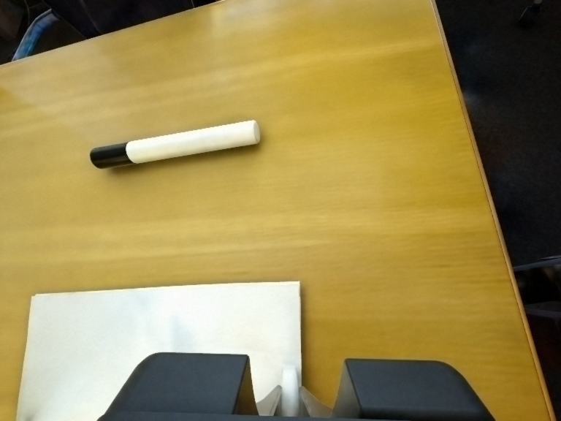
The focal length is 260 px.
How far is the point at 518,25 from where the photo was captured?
0.95m

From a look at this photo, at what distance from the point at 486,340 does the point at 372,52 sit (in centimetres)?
20.3

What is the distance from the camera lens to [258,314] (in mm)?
158

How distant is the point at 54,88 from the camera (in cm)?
27.8

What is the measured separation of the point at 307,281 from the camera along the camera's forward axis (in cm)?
16.3

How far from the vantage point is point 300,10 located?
0.743ft

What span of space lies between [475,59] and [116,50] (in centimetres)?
119.1

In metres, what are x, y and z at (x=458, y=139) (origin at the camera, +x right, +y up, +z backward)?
(0.114, 0.045, -0.165)

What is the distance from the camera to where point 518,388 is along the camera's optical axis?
12.6 cm

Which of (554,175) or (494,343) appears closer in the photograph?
(494,343)

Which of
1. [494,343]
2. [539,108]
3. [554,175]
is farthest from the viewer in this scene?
[539,108]

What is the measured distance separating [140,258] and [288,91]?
0.570 feet

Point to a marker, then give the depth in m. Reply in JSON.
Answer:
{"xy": [135, 154], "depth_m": 0.204}

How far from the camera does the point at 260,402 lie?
98 mm

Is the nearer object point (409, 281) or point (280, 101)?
point (409, 281)

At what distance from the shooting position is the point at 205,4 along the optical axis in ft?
0.88

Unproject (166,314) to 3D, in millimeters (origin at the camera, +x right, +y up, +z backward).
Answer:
(-75, -69, -170)

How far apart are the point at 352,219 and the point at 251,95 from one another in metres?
0.13
